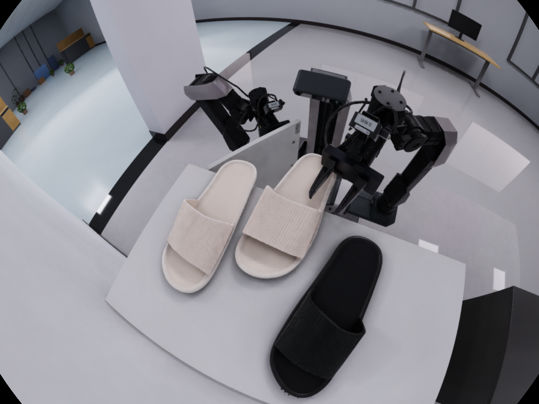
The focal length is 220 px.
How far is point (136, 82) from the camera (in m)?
1.225
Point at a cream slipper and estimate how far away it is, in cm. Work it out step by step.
Location: (268, 254)
Opposite edges: (258, 201), (317, 231)
Size in pixels = sqrt((317 - 258)^2 + (231 - 201)^2) = 66 px
Physical size ≈ 10.3 cm
Distance = focal length * physical size / size in pixels = 220 * 10.3 / 66 = 34.3 cm
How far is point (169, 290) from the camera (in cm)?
30.4
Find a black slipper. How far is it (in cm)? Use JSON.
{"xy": [309, 350], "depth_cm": 21.7}
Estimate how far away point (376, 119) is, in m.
0.262
